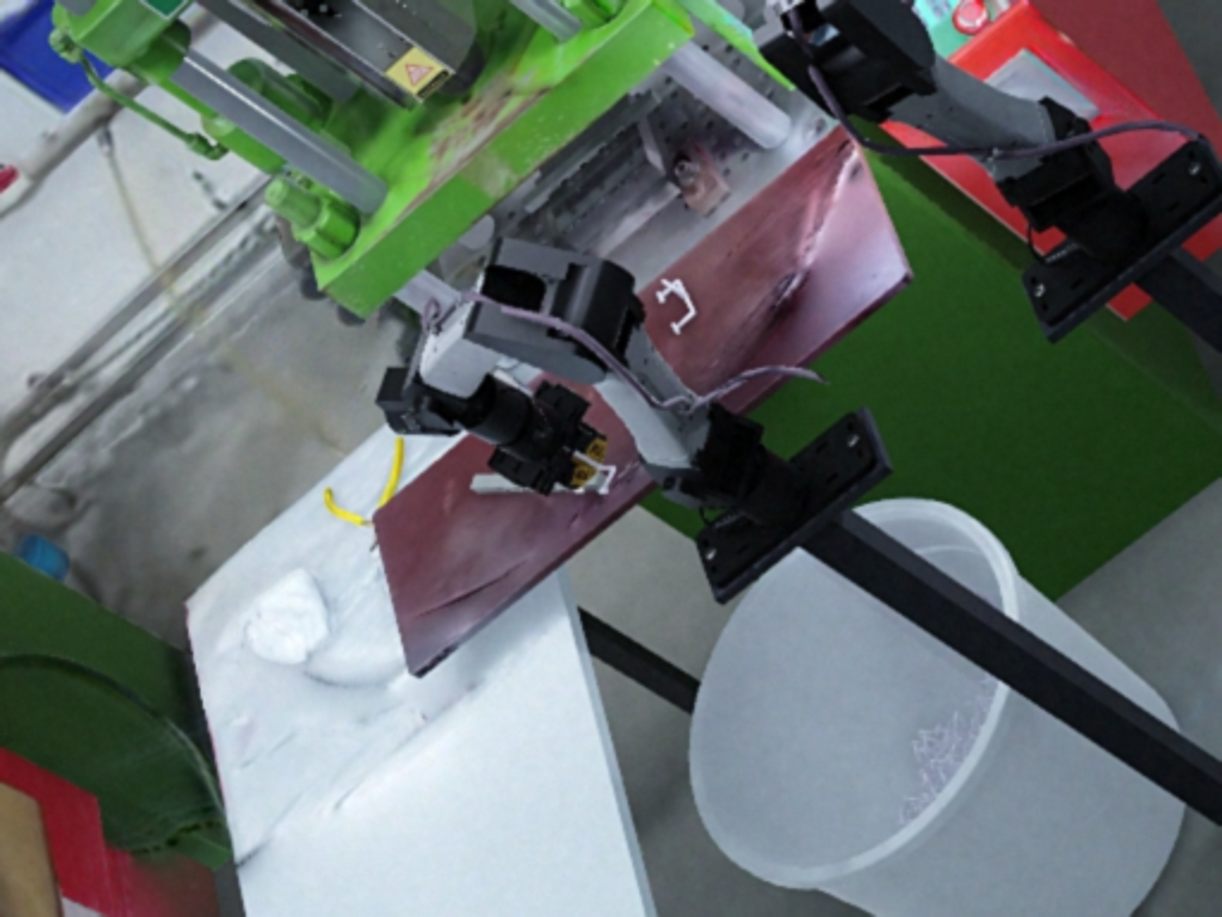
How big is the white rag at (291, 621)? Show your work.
Actual span ~ 10.2 cm
Edges: (259, 654), (325, 587)
Span in pixels = sqrt((325 - 259)**2 + (654 - 587)**2) = 94 px
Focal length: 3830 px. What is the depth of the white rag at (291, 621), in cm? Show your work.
Distance = focal length * actual span / span in pixels = 3830 * 10.2 / 94 = 415.6 cm
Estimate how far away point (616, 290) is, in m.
3.215
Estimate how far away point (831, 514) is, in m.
3.470
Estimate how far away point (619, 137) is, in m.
3.864
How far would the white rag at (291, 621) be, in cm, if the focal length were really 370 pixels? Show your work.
Distance = focal length * actual span / span in pixels = 370 * 10.2 / 94 = 40.1 cm
